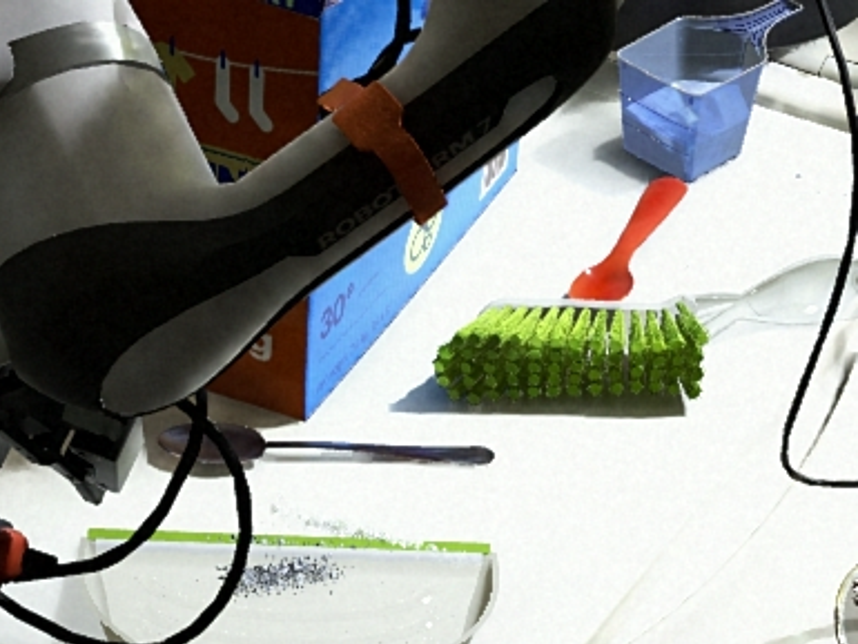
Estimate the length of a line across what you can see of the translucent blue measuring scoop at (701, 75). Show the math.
Real size ~ 8.1 cm
Endpoints: (626, 44), (755, 98)
Size in the image = sqrt((755 - 626)**2 + (98 - 44)**2) = 140 px
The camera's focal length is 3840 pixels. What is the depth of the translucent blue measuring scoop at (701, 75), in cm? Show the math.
Distance from the camera = focal length * real size / size in the image = 3840 * 8.1 / 140 = 222.2 cm
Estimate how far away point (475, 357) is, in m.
2.029
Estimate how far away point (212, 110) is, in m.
1.942
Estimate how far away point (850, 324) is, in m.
2.149
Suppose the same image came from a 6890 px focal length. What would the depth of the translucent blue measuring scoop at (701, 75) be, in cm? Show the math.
Distance from the camera = focal length * real size / size in the image = 6890 * 8.1 / 140 = 398.6 cm
